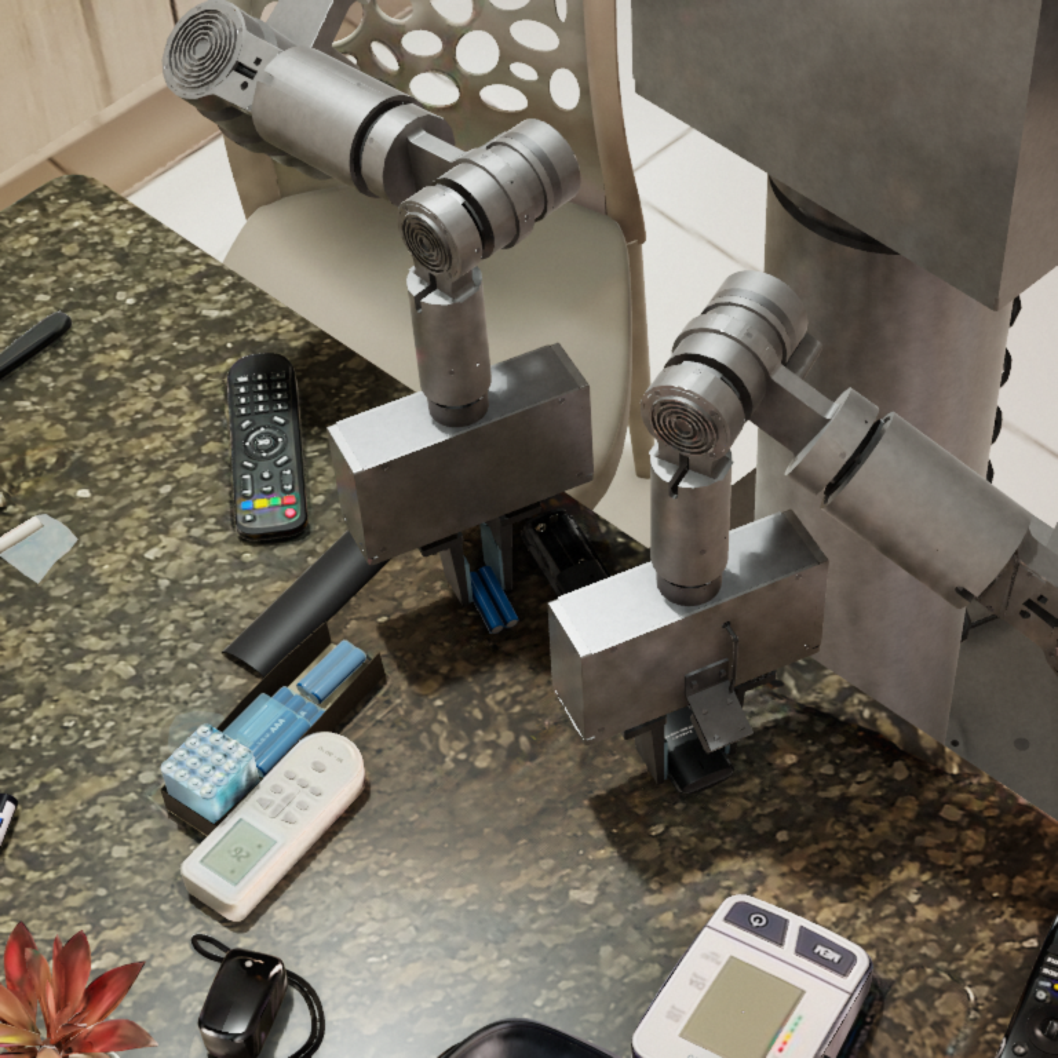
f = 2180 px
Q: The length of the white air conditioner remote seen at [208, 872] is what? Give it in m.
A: 0.13 m, roughly.
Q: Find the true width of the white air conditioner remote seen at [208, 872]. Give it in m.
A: The white air conditioner remote seen at [208, 872]: about 0.05 m.
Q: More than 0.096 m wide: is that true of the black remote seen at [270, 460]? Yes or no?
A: No.
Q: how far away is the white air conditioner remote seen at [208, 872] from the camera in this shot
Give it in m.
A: Maybe 1.26 m.
